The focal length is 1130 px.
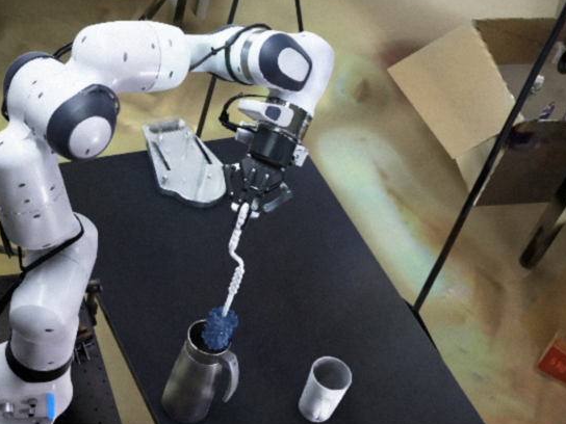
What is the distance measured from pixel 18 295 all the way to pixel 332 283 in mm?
988

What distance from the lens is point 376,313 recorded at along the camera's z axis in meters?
2.600

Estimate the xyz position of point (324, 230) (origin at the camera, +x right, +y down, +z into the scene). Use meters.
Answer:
(0.100, 0.044, 2.741)

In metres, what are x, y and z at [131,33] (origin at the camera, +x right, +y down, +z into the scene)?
(-0.226, -0.267, 1.686)

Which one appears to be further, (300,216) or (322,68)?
(300,216)

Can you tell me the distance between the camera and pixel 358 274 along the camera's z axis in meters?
2.669

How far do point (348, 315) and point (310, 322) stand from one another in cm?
9.8

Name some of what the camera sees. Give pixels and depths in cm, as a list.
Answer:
- metal plate (204,186): 270.3 cm
- white mug (320,403): 229.2 cm
- silver metal jug (181,397): 219.9 cm
- bottle brush (220,340): 208.5 cm

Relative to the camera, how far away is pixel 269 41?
186.7cm

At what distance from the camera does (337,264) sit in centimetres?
267.4

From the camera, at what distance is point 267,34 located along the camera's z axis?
187.8 cm

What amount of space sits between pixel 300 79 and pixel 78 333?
730 millimetres

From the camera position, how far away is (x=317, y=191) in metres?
2.829

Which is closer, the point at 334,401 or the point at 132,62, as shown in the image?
the point at 132,62

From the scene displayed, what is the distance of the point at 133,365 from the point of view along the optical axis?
232.2cm

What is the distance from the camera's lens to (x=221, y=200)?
271.7 centimetres

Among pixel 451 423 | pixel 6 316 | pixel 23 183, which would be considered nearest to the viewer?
pixel 23 183

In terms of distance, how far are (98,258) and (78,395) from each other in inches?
15.50
